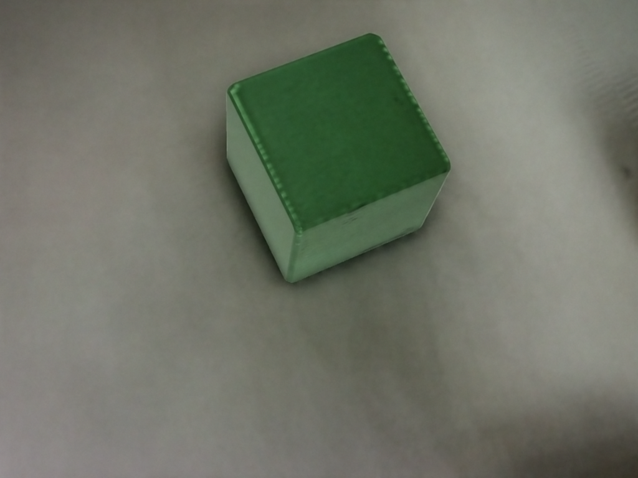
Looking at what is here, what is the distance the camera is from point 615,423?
287 mm

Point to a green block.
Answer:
[319,152]

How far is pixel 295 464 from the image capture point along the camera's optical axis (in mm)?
275

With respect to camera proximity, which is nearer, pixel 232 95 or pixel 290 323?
pixel 232 95

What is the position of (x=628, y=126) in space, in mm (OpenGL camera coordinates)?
(104, 38, -324)

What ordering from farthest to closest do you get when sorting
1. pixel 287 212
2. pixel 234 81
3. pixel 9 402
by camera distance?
pixel 234 81 → pixel 9 402 → pixel 287 212

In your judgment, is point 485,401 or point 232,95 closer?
point 232,95

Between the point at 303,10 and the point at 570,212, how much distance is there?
11.2 centimetres

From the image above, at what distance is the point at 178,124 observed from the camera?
309 mm

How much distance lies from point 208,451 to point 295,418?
0.087 feet

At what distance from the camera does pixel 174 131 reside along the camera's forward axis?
308 millimetres

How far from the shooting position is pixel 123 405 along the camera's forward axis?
0.908 ft

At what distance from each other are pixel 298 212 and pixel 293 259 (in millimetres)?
24

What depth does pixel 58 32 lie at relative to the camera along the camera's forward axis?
1.041 feet

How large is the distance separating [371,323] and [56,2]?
150 mm

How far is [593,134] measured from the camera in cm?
32.1

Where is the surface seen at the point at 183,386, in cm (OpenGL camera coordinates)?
(-4.0, -4.3, -28.0)

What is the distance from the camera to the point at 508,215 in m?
0.31
